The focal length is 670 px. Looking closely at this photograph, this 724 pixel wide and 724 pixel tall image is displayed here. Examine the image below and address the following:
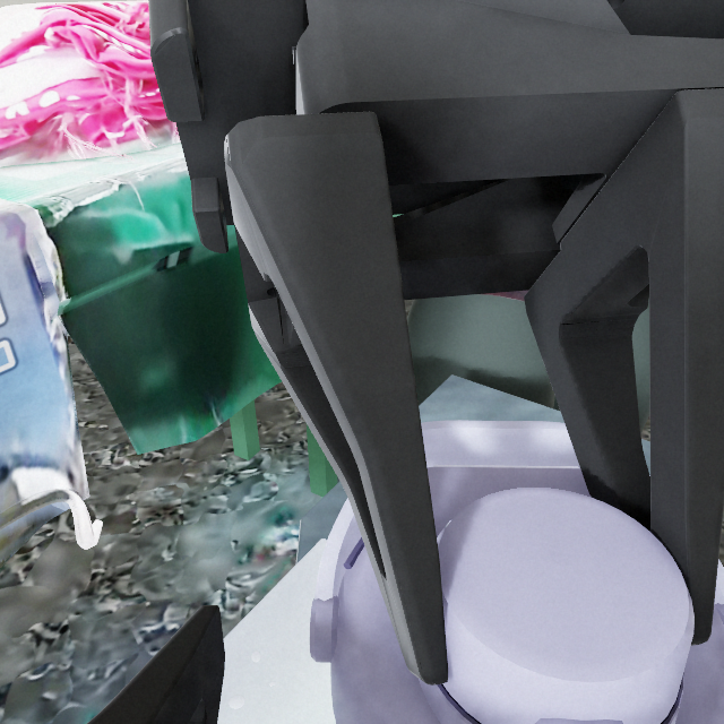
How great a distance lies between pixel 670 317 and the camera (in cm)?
9.7

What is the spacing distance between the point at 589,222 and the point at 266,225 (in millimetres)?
65

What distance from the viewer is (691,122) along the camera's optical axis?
9.2 cm

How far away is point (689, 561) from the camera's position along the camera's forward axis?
3.75 inches

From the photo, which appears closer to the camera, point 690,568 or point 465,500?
point 690,568

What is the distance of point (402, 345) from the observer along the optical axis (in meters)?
0.088

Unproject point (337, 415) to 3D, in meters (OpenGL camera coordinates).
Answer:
(-0.003, -0.008, -0.095)

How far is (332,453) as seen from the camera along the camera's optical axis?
0.387 ft

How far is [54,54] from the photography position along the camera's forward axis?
1.167 ft

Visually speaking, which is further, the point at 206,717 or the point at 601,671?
the point at 206,717

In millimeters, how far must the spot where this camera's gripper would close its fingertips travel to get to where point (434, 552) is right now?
38

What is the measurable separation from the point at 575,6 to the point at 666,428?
6.4 cm

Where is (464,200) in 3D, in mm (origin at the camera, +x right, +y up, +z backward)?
(22, 34, -141)

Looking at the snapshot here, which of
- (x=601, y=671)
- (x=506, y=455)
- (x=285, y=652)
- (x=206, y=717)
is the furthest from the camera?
(x=285, y=652)

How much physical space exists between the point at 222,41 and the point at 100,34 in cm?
32.7

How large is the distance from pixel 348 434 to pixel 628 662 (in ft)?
0.149

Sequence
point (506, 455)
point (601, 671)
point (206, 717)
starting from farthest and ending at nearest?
point (506, 455), point (206, 717), point (601, 671)

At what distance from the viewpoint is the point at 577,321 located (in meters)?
0.136

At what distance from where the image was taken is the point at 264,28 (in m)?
0.102

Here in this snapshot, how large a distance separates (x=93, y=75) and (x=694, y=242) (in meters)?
0.356

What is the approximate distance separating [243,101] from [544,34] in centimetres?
5.1

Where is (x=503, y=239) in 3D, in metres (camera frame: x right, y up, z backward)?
(0.029, 0.025, -0.139)

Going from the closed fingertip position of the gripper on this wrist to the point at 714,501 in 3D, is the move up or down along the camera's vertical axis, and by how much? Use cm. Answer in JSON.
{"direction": "up", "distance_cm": 2.8}

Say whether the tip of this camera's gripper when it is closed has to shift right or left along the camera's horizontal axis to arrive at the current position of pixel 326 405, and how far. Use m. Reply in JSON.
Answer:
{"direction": "left", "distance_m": 0.027}

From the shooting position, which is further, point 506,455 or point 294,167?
point 506,455

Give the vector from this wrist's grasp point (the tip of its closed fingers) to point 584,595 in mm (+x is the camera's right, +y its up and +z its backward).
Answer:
(10, 16, 27)

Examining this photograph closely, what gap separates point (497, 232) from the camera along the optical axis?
0.139 meters
